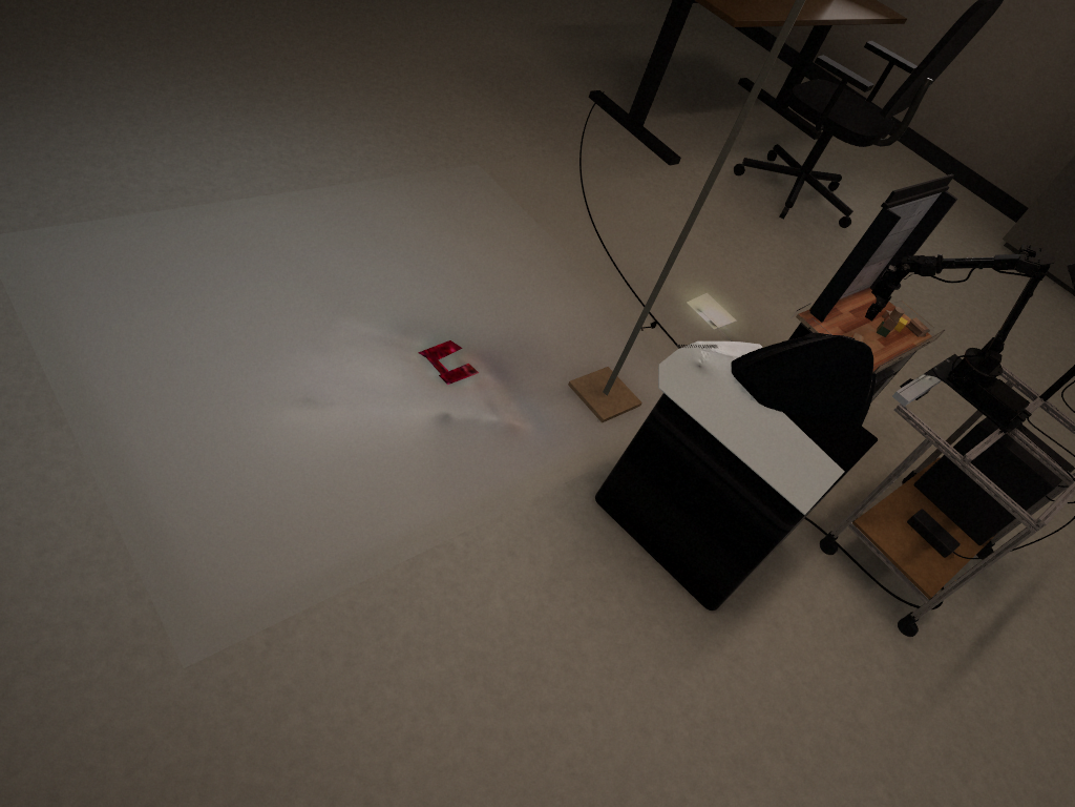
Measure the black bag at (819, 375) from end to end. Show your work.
Physical size ~ 36.1 cm
Endpoints: (730, 363), (875, 383)
Size in the image = sqrt((875 - 730)**2 + (383 - 363)**2) = 146 px
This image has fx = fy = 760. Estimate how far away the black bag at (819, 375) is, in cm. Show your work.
Depth = focal length * physical size / size in the image = 760 * 36.1 / 146 = 187.9 cm
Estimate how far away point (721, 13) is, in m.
3.20
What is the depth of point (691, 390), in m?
1.86
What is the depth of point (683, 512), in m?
1.95
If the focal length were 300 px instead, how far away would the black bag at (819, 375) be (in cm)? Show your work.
Depth = focal length * physical size / size in the image = 300 * 36.1 / 146 = 74.2 cm
